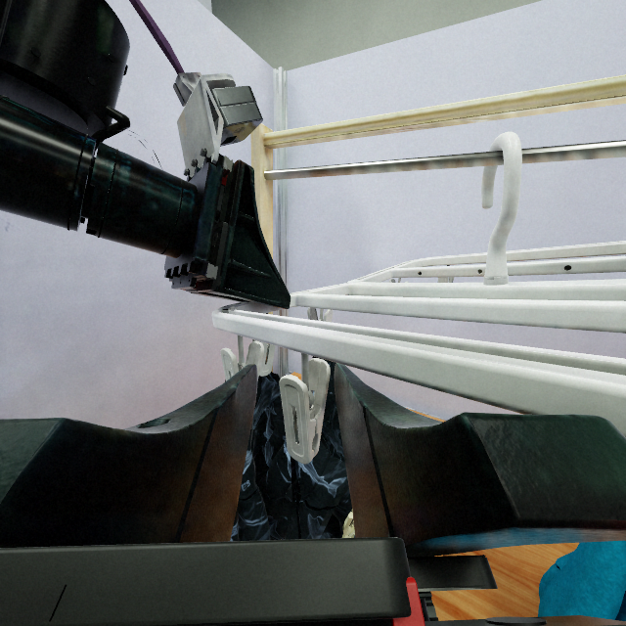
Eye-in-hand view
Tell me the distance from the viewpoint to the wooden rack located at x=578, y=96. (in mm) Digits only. 171
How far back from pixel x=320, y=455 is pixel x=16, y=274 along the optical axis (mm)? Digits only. 115
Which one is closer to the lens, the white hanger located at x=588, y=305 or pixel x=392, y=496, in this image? pixel x=392, y=496
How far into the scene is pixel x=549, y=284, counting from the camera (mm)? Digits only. 191
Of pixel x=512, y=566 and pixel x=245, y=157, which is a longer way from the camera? pixel x=245, y=157
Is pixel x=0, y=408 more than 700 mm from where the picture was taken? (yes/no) no
